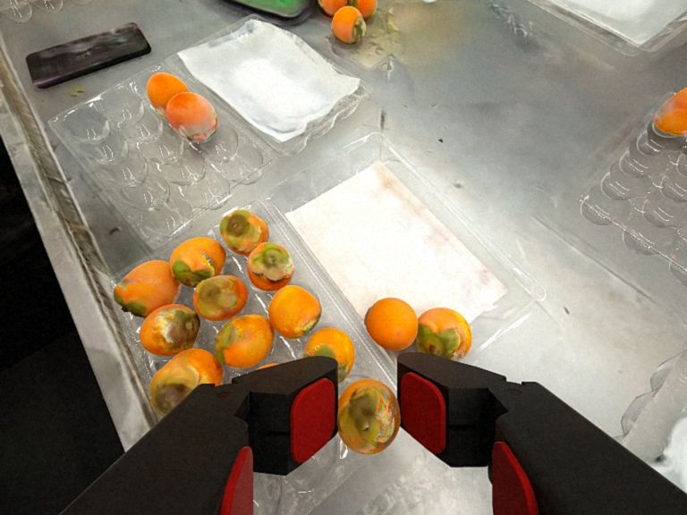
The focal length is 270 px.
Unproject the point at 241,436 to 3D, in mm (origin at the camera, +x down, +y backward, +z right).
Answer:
(62, -95, -36)

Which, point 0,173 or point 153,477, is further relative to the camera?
point 0,173

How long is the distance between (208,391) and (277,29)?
43.4cm

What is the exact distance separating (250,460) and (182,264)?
17.4 cm

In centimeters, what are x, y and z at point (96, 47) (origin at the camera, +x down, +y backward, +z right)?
(-30.3, -39.4, -35.7)

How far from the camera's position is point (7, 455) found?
1.568ft

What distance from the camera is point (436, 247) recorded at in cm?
27.6

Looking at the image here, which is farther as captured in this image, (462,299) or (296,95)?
(296,95)

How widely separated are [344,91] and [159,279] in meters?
0.294

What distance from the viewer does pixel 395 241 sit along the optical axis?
278 millimetres

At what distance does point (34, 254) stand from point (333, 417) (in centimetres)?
67.1

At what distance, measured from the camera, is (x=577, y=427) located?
0.317 feet

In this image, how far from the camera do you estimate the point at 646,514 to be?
0.213 ft

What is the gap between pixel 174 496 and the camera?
0.071 metres

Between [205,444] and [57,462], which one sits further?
[57,462]

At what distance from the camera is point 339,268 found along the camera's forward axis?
267 mm

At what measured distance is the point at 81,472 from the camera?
46.8 centimetres
